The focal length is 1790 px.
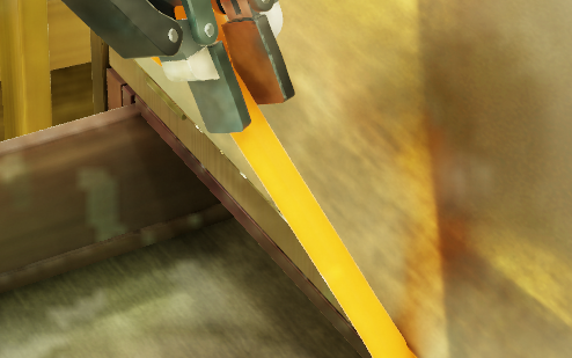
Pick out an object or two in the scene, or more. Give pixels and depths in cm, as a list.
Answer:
- spatula (257, 147): 73.0 cm

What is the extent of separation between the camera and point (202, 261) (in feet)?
3.25

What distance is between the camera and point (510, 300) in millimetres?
705

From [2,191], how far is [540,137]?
0.33 m

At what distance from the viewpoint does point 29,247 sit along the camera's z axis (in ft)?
3.17

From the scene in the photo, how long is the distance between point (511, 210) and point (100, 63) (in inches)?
13.31

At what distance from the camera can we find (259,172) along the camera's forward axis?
729 millimetres

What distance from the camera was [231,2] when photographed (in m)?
0.73

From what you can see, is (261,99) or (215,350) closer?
(261,99)

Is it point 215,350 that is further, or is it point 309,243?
point 215,350

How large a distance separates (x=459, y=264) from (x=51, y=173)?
0.29 meters

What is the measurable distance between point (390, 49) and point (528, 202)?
11.9cm

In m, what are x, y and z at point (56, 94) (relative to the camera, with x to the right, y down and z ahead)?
(-0.232, -0.085, 1.811)

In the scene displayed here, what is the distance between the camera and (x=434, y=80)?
0.78 meters

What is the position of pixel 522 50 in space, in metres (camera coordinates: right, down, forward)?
(0.100, -0.054, 0.754)

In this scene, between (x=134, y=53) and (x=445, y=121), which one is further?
(x=445, y=121)

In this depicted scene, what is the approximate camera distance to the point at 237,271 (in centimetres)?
98.3

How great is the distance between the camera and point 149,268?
38.80 inches
